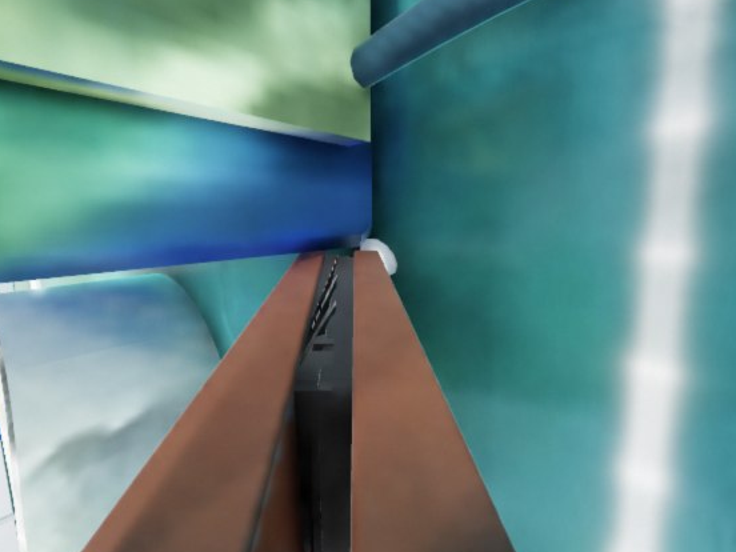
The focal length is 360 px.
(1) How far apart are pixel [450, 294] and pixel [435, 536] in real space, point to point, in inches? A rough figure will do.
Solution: 2 inches
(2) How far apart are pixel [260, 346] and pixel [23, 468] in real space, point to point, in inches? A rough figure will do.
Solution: 3 inches
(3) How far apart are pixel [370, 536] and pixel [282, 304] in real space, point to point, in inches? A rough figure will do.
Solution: 1 inch
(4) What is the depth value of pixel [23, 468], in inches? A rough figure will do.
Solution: 3 inches
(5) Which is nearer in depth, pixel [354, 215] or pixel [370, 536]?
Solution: pixel [370, 536]
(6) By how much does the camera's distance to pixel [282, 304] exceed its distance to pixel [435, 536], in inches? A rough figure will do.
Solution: 1 inch
